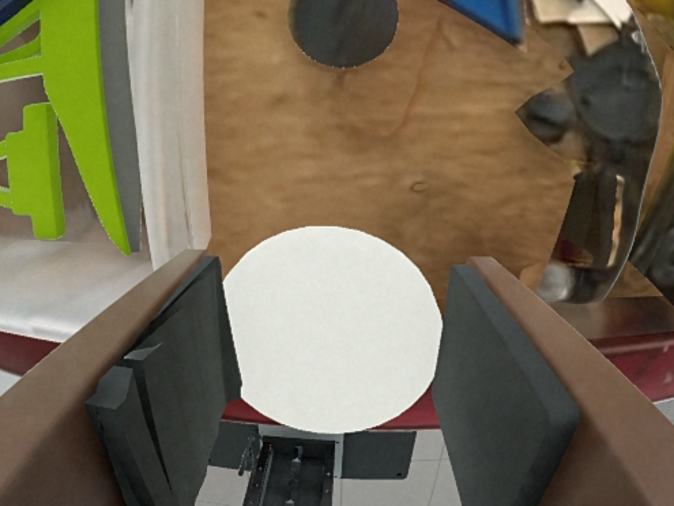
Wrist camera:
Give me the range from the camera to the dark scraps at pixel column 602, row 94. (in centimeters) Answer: 11.4 centimeters
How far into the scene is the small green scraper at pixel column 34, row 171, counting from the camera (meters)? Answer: 0.124 meters
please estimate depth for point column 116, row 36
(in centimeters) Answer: 10.5 centimeters
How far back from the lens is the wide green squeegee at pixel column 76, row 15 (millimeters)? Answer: 100 millimeters
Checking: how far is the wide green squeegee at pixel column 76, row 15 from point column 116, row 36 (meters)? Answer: 0.019 meters
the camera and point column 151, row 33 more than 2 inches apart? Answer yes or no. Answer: yes
